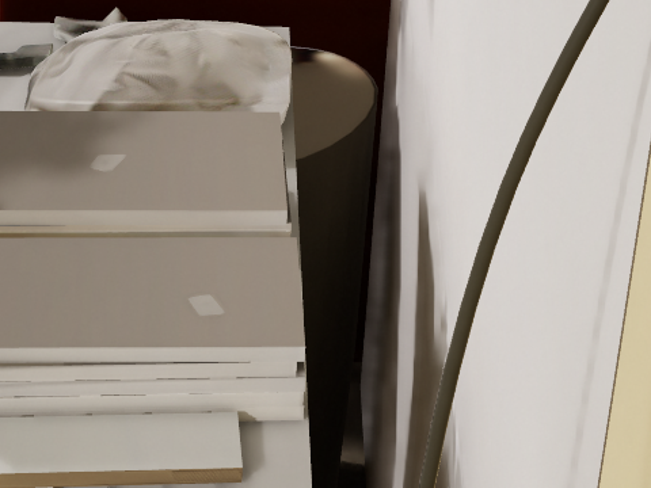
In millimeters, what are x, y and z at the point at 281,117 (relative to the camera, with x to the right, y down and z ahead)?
(-44, -126, 2999)

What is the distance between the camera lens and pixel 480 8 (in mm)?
2622

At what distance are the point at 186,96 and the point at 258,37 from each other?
14.6cm

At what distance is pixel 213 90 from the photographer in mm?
2995

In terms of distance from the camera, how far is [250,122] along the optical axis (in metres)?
2.89

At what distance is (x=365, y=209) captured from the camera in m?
3.57

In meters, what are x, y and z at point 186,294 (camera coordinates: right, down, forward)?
(-0.124, 0.045, 2.699)

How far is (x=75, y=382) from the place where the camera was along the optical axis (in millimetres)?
2662

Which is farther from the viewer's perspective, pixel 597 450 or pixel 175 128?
pixel 175 128

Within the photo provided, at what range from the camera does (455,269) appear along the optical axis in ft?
9.21

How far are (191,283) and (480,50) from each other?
13.32 inches

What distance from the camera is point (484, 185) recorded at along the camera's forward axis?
8.417ft

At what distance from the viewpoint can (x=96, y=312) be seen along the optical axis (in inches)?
105.35

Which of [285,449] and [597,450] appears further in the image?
[285,449]

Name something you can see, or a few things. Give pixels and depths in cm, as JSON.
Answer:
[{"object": "white panel", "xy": [98, 400], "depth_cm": 267.6}]

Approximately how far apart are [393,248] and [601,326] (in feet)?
5.39

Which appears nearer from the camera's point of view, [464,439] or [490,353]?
[490,353]

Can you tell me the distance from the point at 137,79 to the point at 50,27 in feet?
0.66
